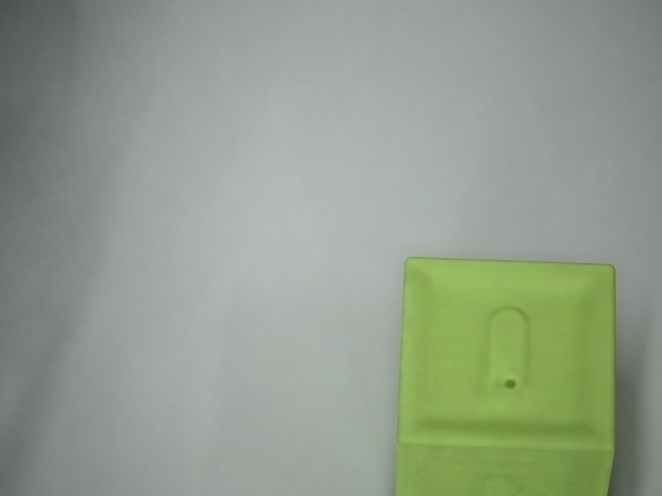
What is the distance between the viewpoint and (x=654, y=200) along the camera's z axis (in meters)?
0.756

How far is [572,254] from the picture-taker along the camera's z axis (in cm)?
74.6

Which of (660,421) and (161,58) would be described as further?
(161,58)

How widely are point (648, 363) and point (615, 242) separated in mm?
39

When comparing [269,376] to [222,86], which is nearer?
[269,376]

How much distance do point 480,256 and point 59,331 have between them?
0.395 feet

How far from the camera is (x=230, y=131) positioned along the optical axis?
770 mm

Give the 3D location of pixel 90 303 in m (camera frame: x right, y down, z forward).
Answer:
(-0.068, 0.016, 0.740)

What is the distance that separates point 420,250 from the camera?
748 mm

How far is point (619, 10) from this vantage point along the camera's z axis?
2.593 feet

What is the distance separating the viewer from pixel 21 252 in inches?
29.50

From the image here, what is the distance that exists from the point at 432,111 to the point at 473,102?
0.013 m

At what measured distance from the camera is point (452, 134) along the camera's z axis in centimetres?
76.8

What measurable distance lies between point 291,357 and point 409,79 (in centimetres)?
9.9

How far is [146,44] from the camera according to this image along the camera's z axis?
2.580 ft

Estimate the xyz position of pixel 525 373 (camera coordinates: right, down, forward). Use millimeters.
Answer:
(49, 32, 666)

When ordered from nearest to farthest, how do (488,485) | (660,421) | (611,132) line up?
1. (488,485)
2. (660,421)
3. (611,132)

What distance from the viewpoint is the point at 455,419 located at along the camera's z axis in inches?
26.00

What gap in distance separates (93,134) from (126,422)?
0.313 ft

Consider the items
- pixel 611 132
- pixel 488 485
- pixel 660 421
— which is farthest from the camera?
pixel 611 132

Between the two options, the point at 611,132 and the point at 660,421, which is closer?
the point at 660,421

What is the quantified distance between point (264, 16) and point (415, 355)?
0.529 feet

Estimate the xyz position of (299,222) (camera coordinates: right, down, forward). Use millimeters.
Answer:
(-9, -7, 753)
